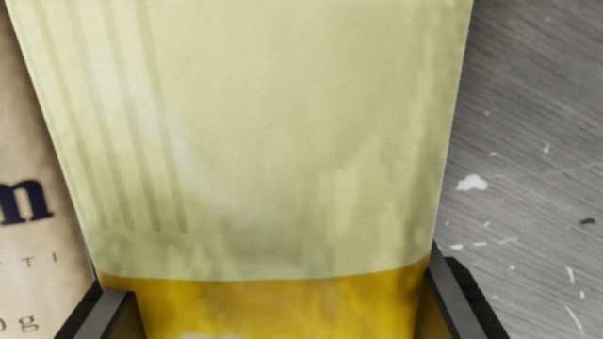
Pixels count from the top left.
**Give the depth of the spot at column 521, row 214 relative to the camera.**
13.8 centimeters

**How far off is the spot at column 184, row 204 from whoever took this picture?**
6.7 centimeters

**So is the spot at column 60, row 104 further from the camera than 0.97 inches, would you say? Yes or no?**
yes

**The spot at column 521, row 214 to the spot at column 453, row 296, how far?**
8.1 centimeters

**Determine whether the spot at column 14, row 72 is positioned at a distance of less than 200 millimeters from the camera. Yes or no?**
yes

